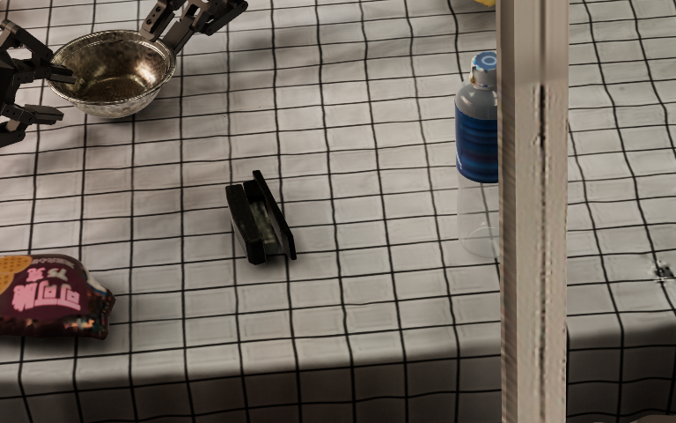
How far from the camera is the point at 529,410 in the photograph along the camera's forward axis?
185.6 cm

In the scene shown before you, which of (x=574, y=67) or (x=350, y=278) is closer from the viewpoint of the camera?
(x=350, y=278)

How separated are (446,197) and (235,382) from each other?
0.989ft

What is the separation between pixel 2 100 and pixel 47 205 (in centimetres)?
13.2

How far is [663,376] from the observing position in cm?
195.3

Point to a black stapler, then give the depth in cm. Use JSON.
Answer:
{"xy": [256, 237], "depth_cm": 199.6}

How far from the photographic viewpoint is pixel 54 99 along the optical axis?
223.5 cm

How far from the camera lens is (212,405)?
1.923 meters

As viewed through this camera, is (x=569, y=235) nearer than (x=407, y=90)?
Yes

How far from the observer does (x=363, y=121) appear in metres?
2.178

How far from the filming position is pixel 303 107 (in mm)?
2201

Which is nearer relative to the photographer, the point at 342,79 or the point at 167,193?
the point at 167,193

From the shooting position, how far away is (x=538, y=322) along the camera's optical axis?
1.796 meters

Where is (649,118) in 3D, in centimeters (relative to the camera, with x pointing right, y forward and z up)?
(30.9, 215.6, 9.2)

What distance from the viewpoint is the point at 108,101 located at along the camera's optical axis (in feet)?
7.066

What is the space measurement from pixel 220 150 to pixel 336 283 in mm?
240

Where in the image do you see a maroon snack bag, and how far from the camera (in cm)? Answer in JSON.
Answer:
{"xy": [26, 285], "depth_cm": 195.1}

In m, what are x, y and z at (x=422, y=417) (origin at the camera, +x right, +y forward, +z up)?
(0.075, 1.948, -0.184)

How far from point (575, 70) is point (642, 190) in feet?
0.688
